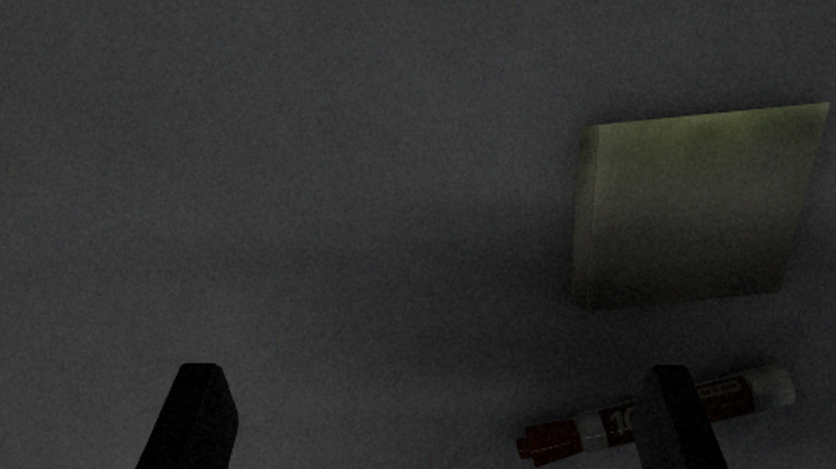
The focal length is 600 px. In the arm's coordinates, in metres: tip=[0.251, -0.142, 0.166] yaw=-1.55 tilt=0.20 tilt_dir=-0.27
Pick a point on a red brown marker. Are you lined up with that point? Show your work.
Red brown marker: at (736, 399)
Where the gripper would land: (423, 178)
Error right in the image: about 0.132 m
Error up in the image: about -0.098 m
Image right, in the arm's axes = (cos(yaw), sin(yaw)) = (cos(-1.55), sin(-1.55)) = (0.021, -1.000)
Image up, in the arm's axes = (-sin(yaw), cos(yaw)) = (1.000, 0.021)
Move = error right * image right + error up * image up = 0.132 * (0.021, -1.000) + (-0.098) * (1.000, 0.021) = (-0.095, -0.134) m
Target = tip + move = (0.251, -0.142) + (-0.095, -0.134) = (0.156, -0.276) m
Length of the move = sqrt((-0.095)^2 + (-0.134)^2) = 0.164 m
Lined up (within 0.02 m)? 0.164 >= 0.02, so no
